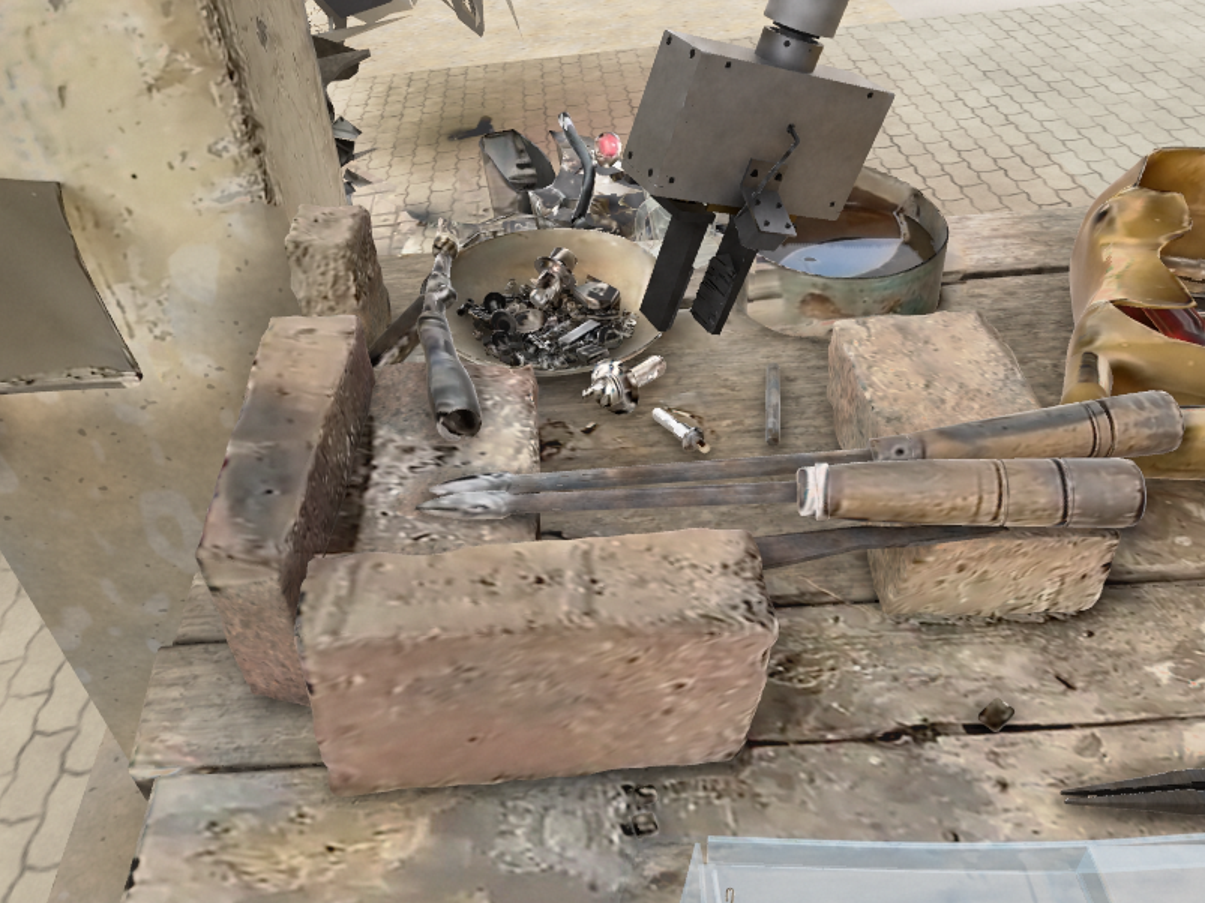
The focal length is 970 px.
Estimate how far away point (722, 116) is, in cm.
54.7
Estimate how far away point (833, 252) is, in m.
0.76
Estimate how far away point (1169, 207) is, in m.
0.64
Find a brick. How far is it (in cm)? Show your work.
Pixel: (575, 615)
Opposite edges: (303, 679), (777, 638)
Span in pixels = sqrt((777 - 303)**2 + (679 - 638)**2) = 476 px
Real span ~ 21.0 cm
Depth = focal length * real span / span in pixels = 970 * 21.0 / 476 = 42.8 cm
